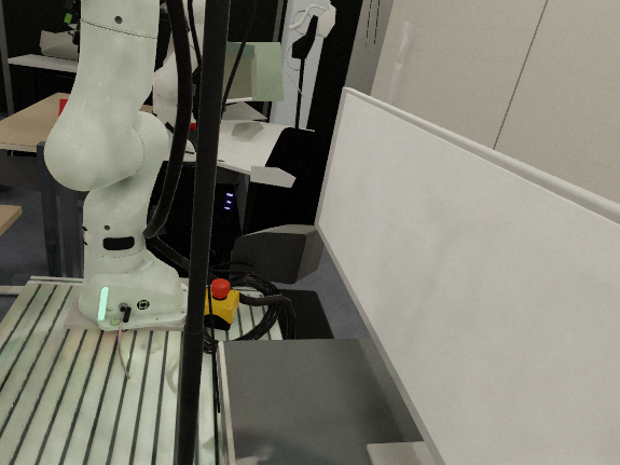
Which is further into the scene, the point at (x=360, y=353) or the point at (x=253, y=424)? point at (x=360, y=353)
Compare the depth of the point at (x=290, y=200) and the point at (x=28, y=229). Which is farther? point at (x=28, y=229)
Tell me how far into the scene the point at (x=102, y=426) sits, measured from the camera. Report lengths in centimeters. No need to be exact. Leave out the unit. 61
Along the viewing direction, how far away is the point at (x=318, y=326), in centimeters? No need to be exact. Leave out the unit. 140
Work out how far the point at (x=156, y=453) is from the camera's viewpoint. Report lengths in centimeters. No need to be exact. Leave out the unit. 59
Can you measure the point at (x=102, y=426) to the point at (x=253, y=424), in centimeters? No need to be exact. Leave out the unit. 23
Can you estimate how far the point at (x=290, y=200) is from the point at (x=360, y=353), in centimeters? No need to be exact. Leave out the unit. 70
